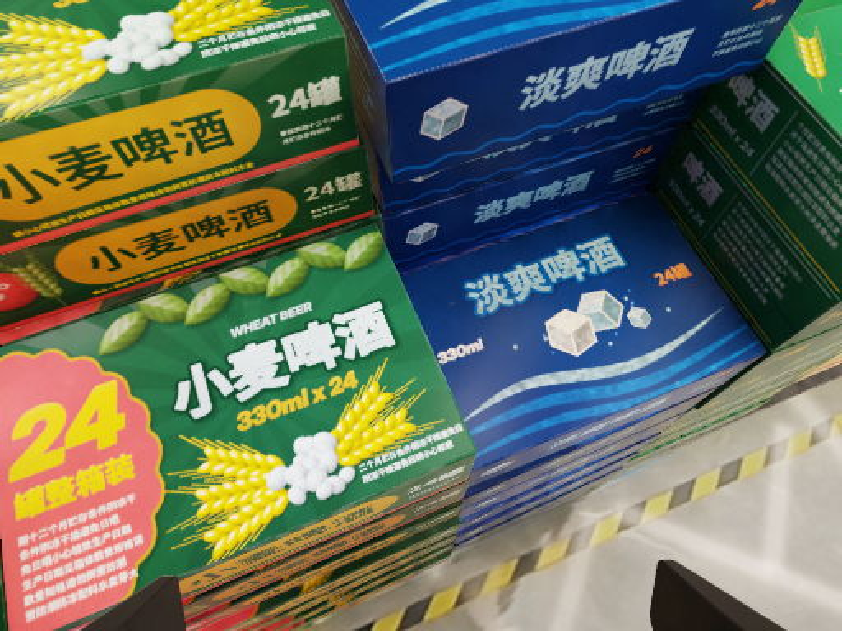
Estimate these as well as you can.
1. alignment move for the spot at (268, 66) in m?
left: 0.110 m, then up: 0.124 m
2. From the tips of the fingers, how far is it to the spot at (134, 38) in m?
around 0.449 m
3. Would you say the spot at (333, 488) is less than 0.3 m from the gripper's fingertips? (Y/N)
N
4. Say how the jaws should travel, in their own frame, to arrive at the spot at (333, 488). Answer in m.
left: 0.076 m, then down: 0.222 m, then forward: 0.344 m
